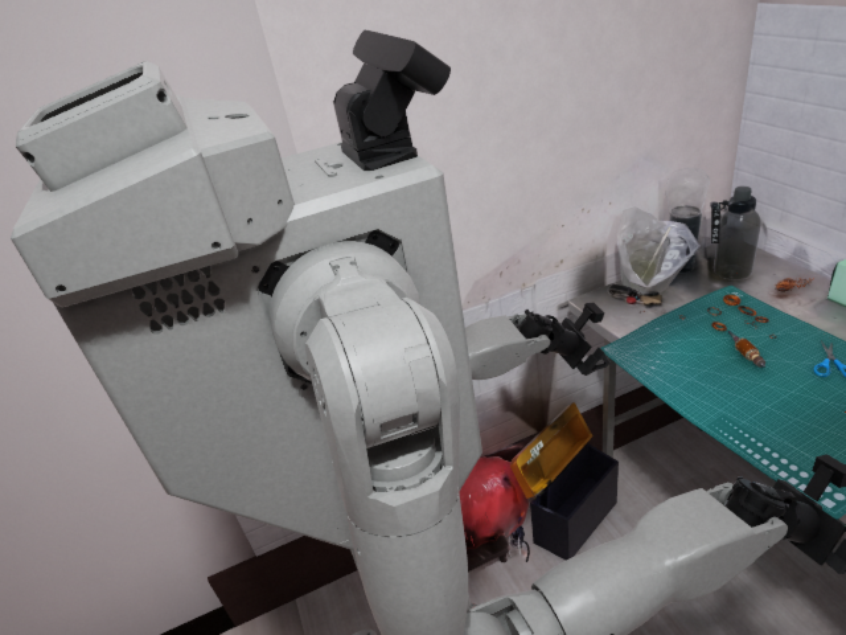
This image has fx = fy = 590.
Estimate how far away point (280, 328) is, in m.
0.573
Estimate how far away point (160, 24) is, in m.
1.087
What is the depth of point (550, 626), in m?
0.695
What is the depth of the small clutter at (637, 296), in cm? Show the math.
Actual size ≈ 14.3 cm
Edge pixels: (609, 291), (660, 301)
Size in pixels = √((660 - 609)² + (301 - 291)²) = 52 px
Distance from the camera = focal length × actual size / size in pixels = 590 × 14.3 / 52 = 162.2 cm
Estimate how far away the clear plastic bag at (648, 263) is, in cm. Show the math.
Actual size ≈ 21.1 cm
Edge pixels: (639, 292), (664, 220)
Size in pixels = √((664 - 639)² + (292 - 220)²) = 76 px
Distance from the camera = focal length × actual size / size in pixels = 590 × 21.1 / 76 = 163.8 cm
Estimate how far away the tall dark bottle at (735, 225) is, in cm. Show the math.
Actual size ≈ 25.1 cm
Edge pixels: (734, 190), (737, 278)
Size in pixels = √((737 - 734)² + (278 - 190)²) = 88 px
Distance from the camera = focal length × actual size / size in pixels = 590 × 25.1 / 88 = 168.3 cm
